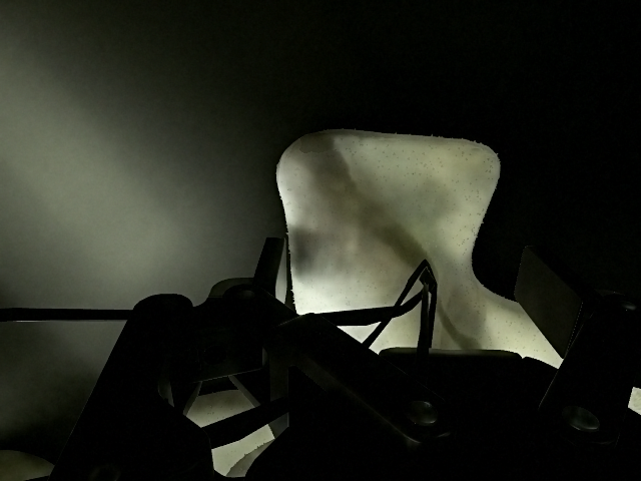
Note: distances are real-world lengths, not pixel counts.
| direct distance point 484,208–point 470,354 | 8.2 centimetres. |
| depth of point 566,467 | 7.2 centimetres. |
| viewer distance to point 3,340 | 20.8 centimetres. |
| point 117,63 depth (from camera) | 15.6 centimetres. |
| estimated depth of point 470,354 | 10.0 centimetres. |
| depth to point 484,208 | 16.7 centimetres. |
